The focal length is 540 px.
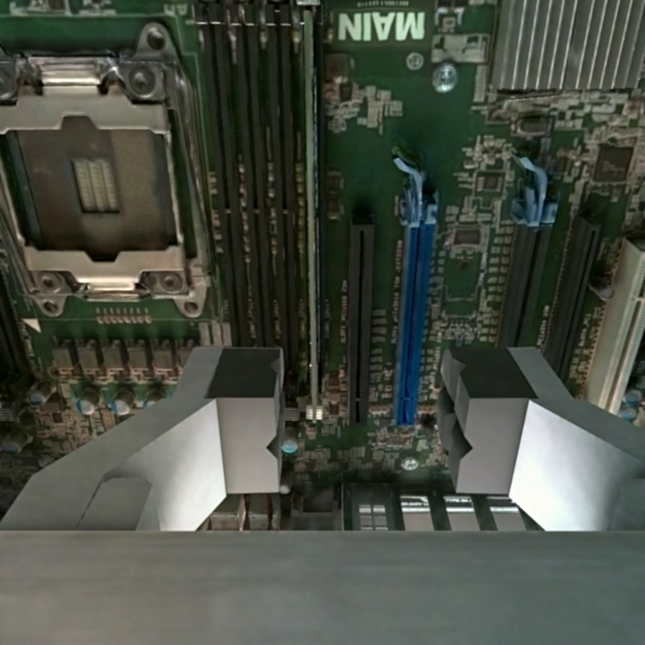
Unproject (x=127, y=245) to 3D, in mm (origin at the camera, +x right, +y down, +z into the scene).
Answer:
(-73, -29, 204)

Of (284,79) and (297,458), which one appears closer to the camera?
(284,79)

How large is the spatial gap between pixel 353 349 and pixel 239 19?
0.119 m

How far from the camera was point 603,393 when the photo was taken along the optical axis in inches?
8.59

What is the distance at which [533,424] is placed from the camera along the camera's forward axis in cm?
7.5

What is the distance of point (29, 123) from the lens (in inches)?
7.04

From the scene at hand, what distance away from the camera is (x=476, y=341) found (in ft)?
0.735

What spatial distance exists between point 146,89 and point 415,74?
0.087 metres

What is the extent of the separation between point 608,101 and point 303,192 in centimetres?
10.7

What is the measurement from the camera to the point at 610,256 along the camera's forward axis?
8.12 inches

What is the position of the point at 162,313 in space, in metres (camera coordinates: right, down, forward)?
(-0.065, -0.003, 0.219)

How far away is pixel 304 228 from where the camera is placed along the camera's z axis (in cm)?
20.2

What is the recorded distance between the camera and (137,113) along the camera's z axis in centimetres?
17.7

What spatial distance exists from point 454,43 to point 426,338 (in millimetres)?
108

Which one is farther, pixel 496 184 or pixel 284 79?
pixel 496 184

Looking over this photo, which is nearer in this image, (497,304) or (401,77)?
(401,77)

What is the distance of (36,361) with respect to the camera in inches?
9.08
